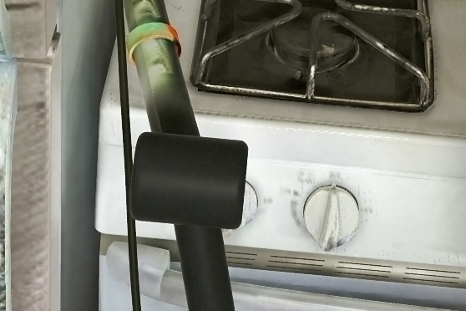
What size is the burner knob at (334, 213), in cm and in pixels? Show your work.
Actual size ≈ 5.2 cm
Edge pixels: (307, 230), (357, 200)
Size in the image = √((357 - 307)² + (230 - 200)²) = 58 px
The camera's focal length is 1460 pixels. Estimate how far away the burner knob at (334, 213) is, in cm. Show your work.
Distance from the camera = focal length × actual size / size in the image = 1460 × 5.2 / 58 = 130.9 cm
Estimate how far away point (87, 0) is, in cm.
135.1
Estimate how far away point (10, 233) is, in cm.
122.4
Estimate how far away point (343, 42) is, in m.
1.381
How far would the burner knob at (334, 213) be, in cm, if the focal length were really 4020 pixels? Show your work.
Distance from the camera = focal length × actual size / size in the image = 4020 × 5.2 / 58 = 360.4 cm
